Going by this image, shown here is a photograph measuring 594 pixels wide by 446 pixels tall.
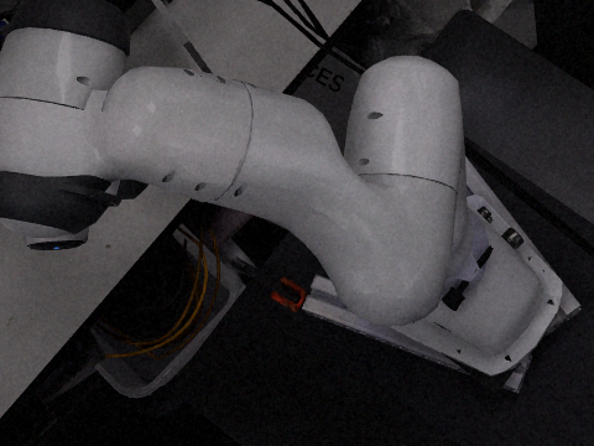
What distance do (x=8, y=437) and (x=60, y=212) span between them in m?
1.03

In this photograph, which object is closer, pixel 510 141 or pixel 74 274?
pixel 510 141

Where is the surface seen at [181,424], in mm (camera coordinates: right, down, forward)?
(-229, 399, 2803)

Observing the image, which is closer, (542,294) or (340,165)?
(340,165)

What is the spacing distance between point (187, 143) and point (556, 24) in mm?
1886

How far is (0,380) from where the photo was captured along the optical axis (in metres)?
2.02

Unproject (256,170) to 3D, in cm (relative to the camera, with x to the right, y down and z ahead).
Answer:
(-3.4, -4.5, 119.8)

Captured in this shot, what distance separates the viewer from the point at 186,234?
2.24 metres

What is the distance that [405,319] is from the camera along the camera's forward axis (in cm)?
128.9

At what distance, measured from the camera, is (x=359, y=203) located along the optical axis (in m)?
1.24

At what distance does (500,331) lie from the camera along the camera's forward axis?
5.103ft

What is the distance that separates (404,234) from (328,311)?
43.0 centimetres

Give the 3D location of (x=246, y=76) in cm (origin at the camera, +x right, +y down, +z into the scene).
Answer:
(-7.3, -21.4, 206.2)

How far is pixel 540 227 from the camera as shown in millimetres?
1692

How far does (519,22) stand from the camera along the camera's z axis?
2713 millimetres

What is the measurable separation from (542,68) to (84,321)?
2.431 ft

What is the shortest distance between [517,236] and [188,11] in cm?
74.2

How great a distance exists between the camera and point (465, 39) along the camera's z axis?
70.05 inches

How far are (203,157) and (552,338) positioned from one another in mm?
642

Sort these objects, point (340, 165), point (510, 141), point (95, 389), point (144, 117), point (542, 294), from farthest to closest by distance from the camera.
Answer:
point (95, 389) > point (510, 141) > point (542, 294) > point (340, 165) > point (144, 117)

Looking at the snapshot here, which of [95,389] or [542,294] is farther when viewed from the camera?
[95,389]

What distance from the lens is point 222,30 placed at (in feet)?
6.85

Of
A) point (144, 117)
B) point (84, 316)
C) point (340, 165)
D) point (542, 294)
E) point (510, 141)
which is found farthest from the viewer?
point (84, 316)
